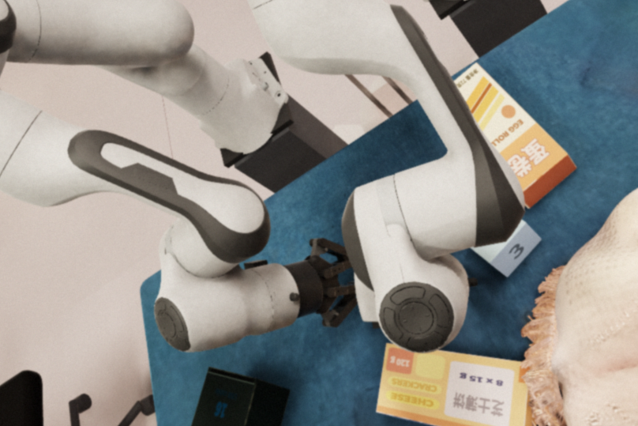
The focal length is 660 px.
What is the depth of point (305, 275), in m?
0.908
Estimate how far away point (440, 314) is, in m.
0.613
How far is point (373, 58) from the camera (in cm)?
61.6
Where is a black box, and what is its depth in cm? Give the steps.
Location: (234, 403)
Endpoints: (199, 400), (280, 423)
Apparent size = sqrt((280 - 199)**2 + (423 - 400)**2) = 84 px
Actual size ~ 13.2 cm
Distance = focal length * actual size / apparent size = 660 * 13.2 / 84 = 103.7 cm
